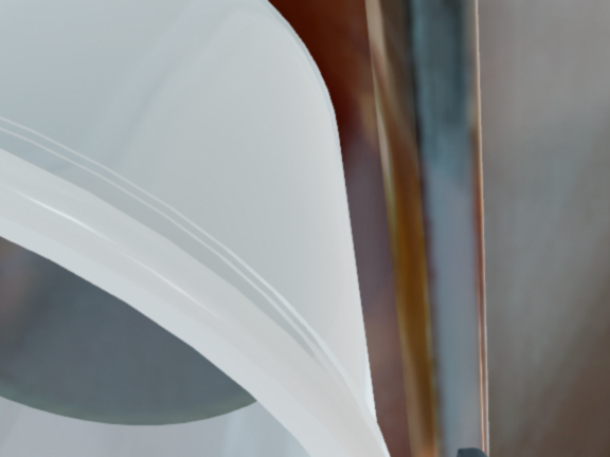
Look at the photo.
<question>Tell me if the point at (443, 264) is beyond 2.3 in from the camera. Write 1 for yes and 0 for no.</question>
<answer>1</answer>
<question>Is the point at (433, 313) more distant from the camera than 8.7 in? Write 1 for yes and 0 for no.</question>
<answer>0</answer>
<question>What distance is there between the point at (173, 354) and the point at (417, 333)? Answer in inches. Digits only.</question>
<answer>2.0</answer>
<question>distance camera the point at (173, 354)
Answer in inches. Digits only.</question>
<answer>6.8</answer>
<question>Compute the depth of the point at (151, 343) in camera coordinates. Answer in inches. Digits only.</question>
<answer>6.8</answer>
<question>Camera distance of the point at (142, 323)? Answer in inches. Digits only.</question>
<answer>6.6</answer>
